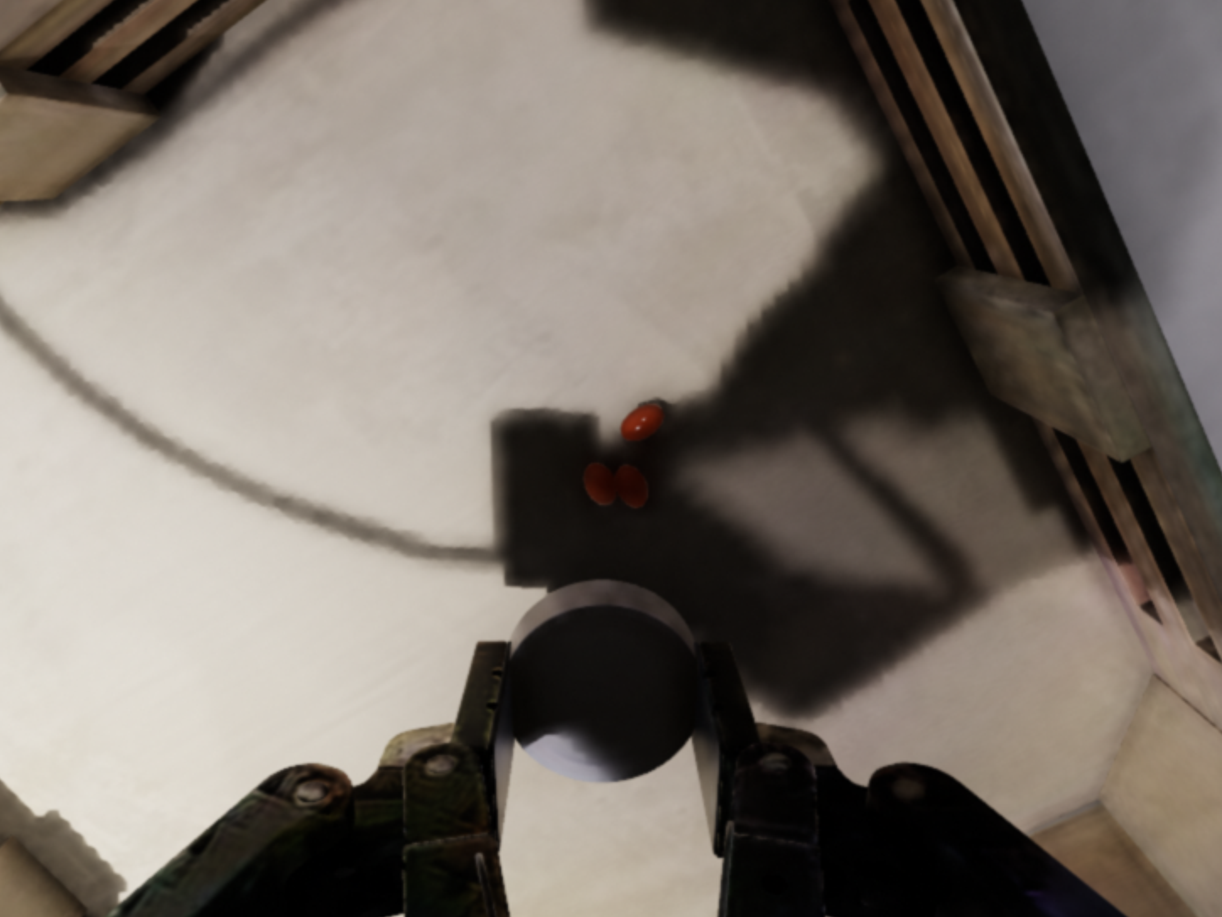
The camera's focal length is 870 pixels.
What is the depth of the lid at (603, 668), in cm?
17.7
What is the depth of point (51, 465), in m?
0.199
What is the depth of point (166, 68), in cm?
16.9
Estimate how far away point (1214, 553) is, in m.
0.151
